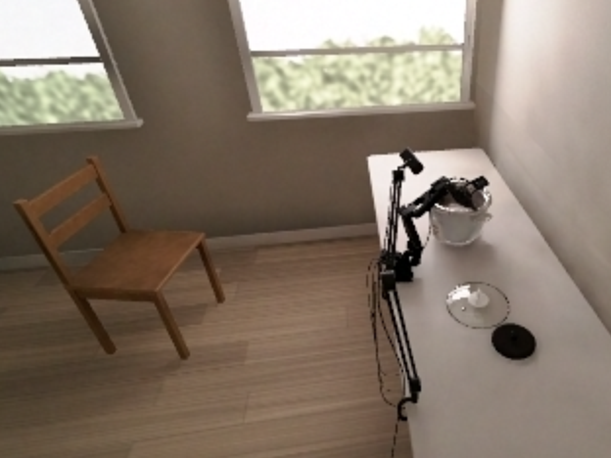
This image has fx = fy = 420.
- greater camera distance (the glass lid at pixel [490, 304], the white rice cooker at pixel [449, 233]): the white rice cooker
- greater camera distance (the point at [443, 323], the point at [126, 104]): the point at [126, 104]
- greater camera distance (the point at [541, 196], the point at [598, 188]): the point at [541, 196]
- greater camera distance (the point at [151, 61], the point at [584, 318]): the point at [151, 61]
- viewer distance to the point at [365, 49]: 2.14 m
